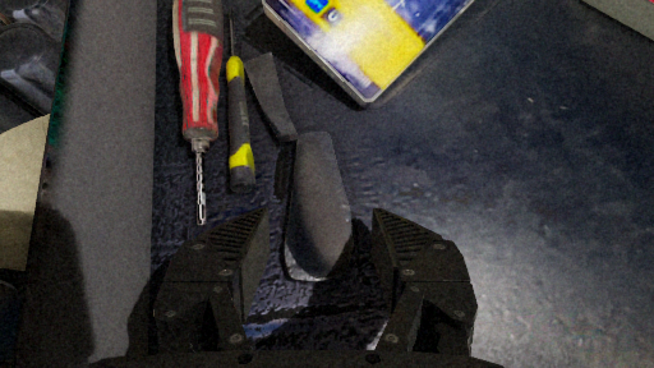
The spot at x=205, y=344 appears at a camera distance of 112 mm.
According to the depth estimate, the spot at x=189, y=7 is 234 mm from the camera.
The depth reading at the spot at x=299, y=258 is 204 mm.
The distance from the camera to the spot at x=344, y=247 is 206 mm.
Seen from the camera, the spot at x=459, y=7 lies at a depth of 237 mm.
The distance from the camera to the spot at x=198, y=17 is 233 mm.
